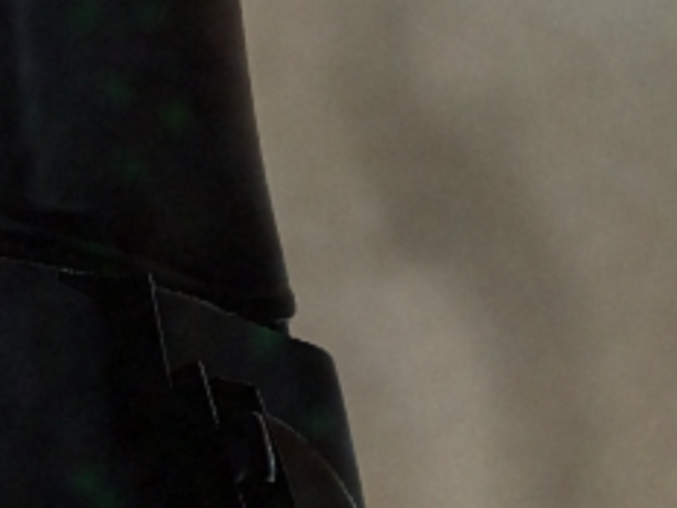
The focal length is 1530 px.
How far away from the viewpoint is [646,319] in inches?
12.49

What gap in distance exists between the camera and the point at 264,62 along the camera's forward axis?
0.293 metres

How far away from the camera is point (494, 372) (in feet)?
1.031

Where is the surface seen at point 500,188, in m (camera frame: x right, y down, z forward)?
(0.032, -0.013, 0.306)

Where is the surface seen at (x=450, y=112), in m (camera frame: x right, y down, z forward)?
(0.022, -0.028, 0.301)

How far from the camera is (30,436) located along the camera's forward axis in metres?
0.100

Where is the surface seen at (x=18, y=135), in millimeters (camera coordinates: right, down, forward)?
(-23, -8, 110)

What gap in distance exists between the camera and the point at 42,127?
0.112 meters

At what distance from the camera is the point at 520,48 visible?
0.986 ft

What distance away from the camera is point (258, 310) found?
13.7 cm

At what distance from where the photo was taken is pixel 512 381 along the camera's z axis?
12.41 inches

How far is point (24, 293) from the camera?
0.104 meters
